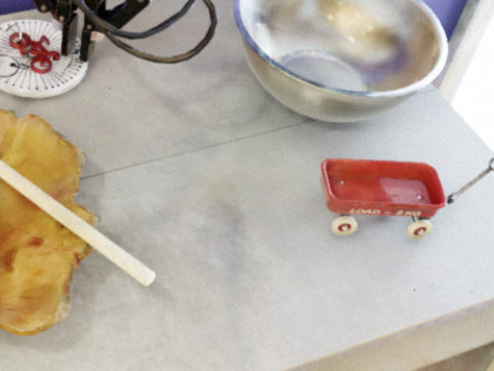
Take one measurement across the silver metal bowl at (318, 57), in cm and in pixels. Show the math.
Real size ≈ 19.5 cm
Edge pixels: (240, 40), (447, 40)
Apparent size = 447 - 240 = 207 px
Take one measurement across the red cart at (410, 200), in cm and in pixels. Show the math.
Real size ≈ 6.4 cm
Edge pixels: (410, 161), (410, 238)
Apparent size = 238 - 161 = 77 px
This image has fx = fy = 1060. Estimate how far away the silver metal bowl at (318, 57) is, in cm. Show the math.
Distance from the camera = focal length · real size / apparent size = 1060 · 19.5 / 207 = 99.9 cm
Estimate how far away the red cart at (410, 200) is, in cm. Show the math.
Distance from the camera = focal length · real size / apparent size = 1060 · 6.4 / 77 = 88.1 cm
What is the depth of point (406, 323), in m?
0.824
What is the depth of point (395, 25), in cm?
102.4
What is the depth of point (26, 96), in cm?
95.0
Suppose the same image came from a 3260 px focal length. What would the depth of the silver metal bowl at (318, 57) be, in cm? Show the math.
Distance from the camera = focal length · real size / apparent size = 3260 · 19.5 / 207 = 307.1 cm
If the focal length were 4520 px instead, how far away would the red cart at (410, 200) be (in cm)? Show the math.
Distance from the camera = focal length · real size / apparent size = 4520 · 6.4 / 77 = 375.7 cm
